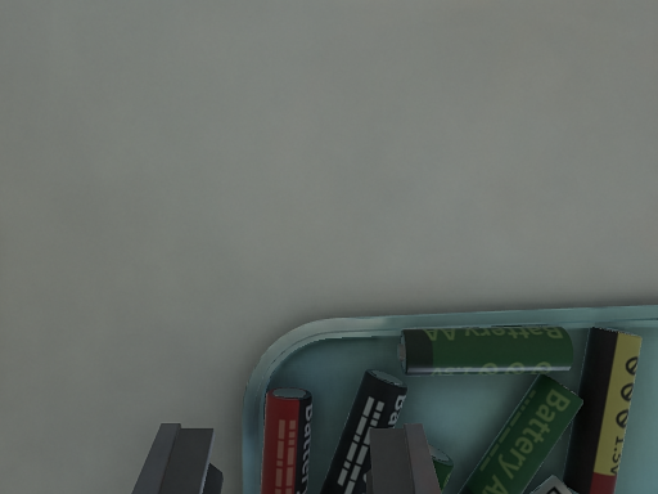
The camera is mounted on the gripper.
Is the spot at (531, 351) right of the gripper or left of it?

Right.

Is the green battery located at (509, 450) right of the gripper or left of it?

Right.

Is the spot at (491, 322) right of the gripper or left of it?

Right.

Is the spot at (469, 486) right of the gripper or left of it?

Right.

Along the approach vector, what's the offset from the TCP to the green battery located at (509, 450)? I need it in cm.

1.8 cm.

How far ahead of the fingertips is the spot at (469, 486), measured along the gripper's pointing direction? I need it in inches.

0.6 in.

